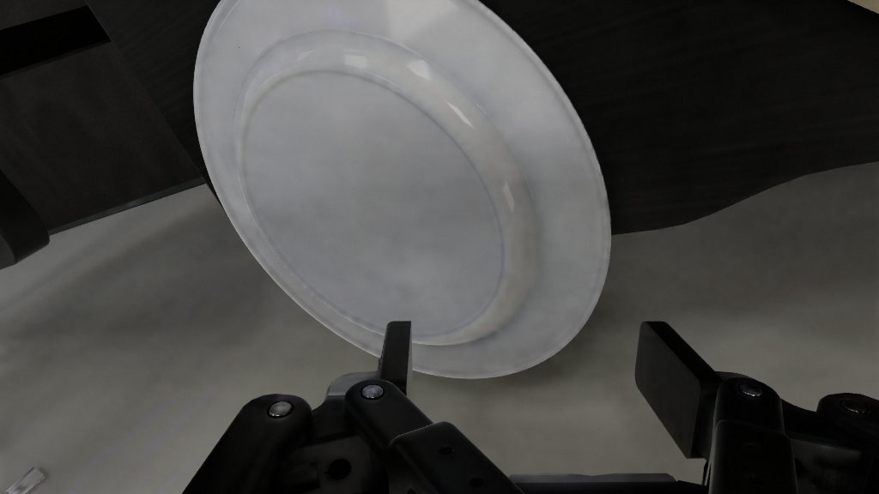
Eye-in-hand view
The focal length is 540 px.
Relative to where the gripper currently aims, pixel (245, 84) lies 9.7 cm left and 7.6 cm up.
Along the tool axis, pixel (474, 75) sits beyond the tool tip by 1.8 cm.
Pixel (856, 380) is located 15.0 cm from the end effector's fingertips.
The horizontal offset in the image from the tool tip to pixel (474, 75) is 1.4 cm left.
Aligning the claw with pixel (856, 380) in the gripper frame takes 14.1 cm right and 3.7 cm down.
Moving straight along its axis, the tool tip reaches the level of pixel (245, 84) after 6.3 cm.
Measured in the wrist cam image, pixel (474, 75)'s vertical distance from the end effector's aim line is 7.8 cm up.
